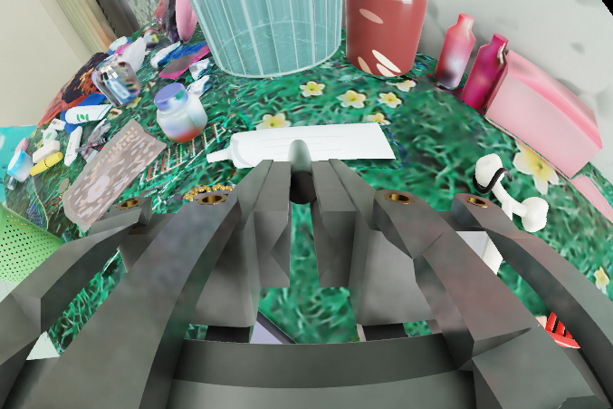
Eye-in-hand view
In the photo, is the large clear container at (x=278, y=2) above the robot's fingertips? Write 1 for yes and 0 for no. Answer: 1
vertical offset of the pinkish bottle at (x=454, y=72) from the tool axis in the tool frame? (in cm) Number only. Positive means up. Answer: 9.9
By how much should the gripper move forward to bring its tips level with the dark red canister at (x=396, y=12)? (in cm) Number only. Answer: 16.7
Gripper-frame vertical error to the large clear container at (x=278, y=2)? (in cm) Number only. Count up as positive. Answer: 15.1
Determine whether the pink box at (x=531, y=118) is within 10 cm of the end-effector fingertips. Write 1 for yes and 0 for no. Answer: 0
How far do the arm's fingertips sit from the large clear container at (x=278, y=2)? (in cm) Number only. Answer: 23.1
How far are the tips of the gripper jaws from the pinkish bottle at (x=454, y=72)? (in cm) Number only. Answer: 29.5
